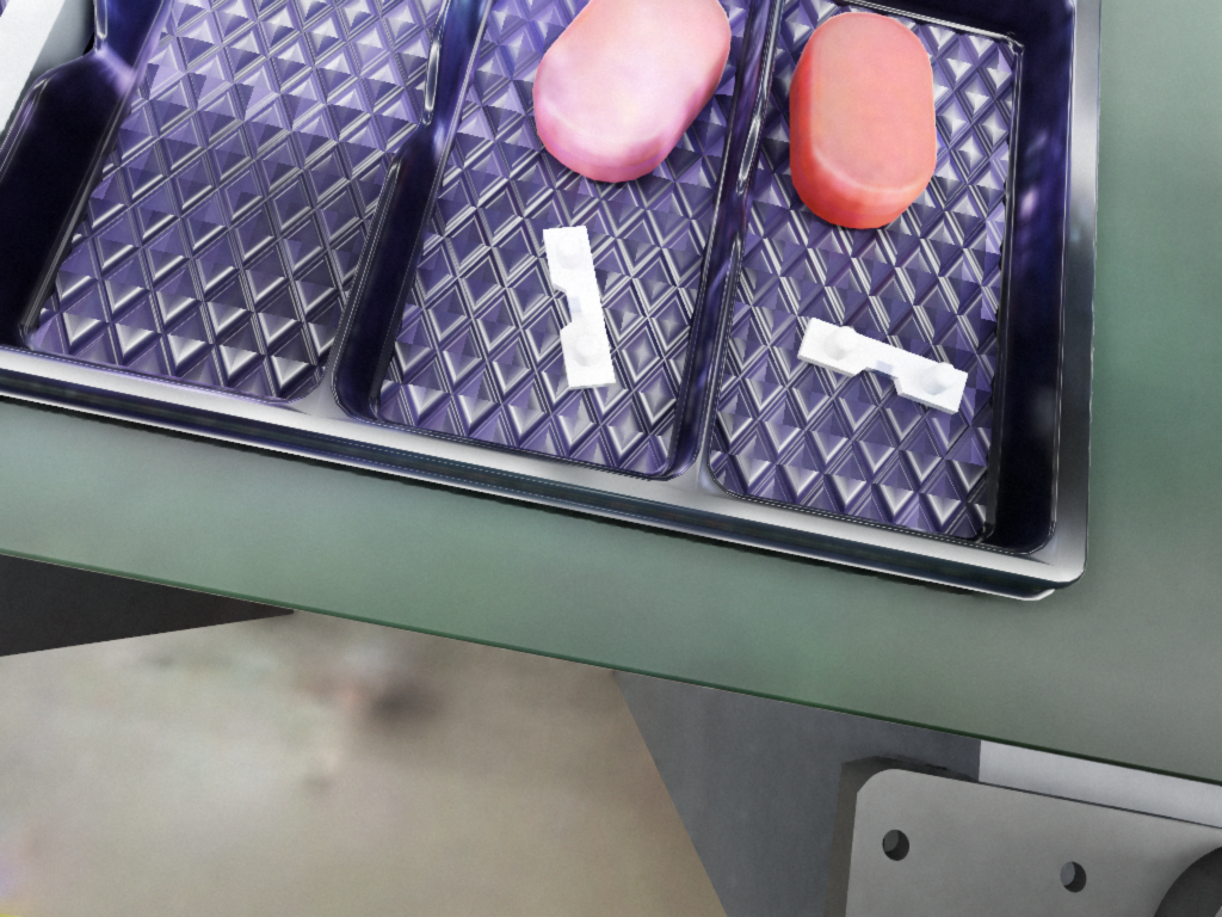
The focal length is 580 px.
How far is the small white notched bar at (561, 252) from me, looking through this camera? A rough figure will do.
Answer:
0.14 m
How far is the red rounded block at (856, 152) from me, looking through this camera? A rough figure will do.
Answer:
0.14 m
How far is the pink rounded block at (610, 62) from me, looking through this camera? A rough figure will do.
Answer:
0.14 m
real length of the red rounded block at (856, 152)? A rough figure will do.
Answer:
0.06 m
